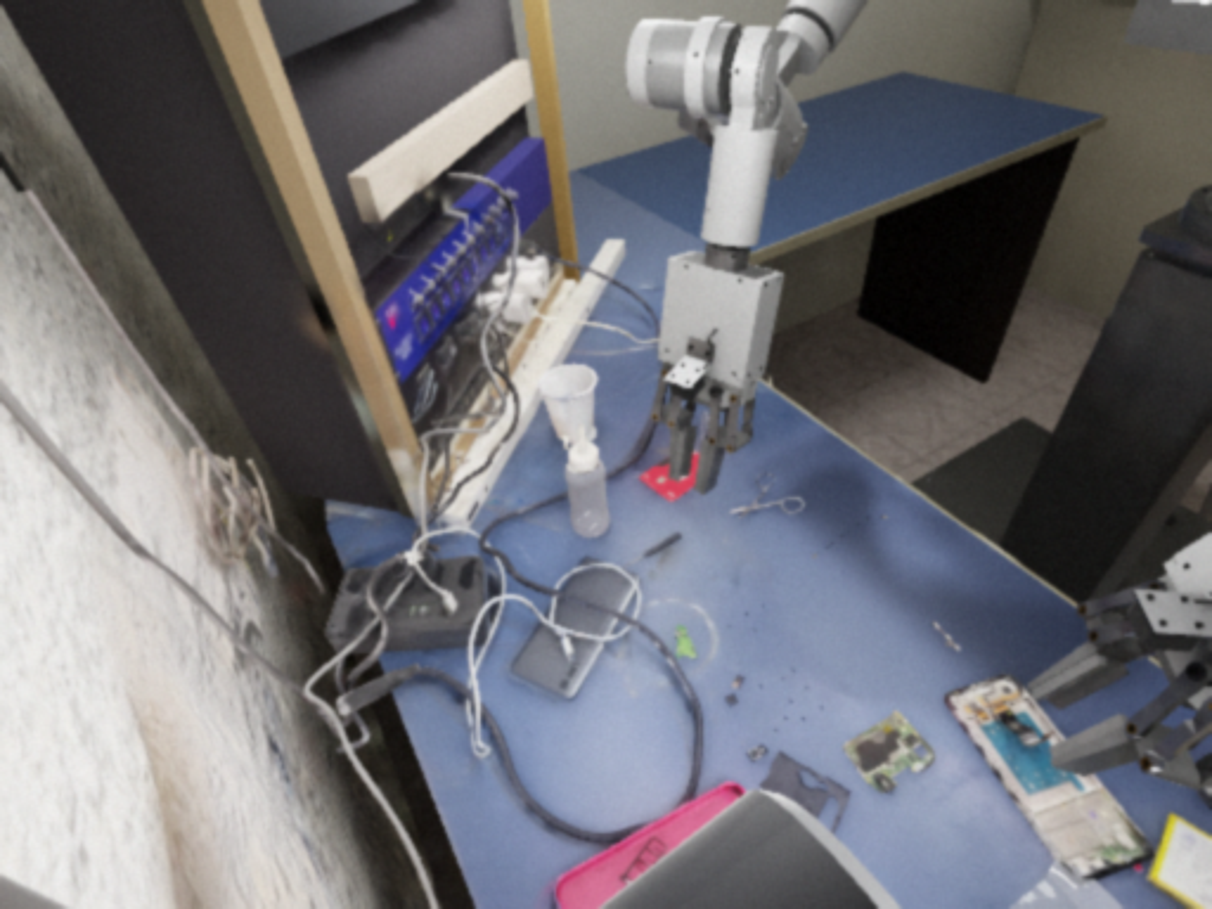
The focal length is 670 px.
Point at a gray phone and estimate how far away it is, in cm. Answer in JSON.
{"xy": [552, 668], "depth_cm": 63.9}
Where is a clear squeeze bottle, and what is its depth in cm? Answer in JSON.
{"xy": [583, 486], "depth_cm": 70.2}
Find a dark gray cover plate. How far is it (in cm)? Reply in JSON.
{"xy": [787, 768], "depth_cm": 56.0}
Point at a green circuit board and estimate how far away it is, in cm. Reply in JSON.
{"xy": [879, 765], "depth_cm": 55.4}
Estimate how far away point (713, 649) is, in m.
0.648
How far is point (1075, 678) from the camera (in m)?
0.430
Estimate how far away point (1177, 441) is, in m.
0.769
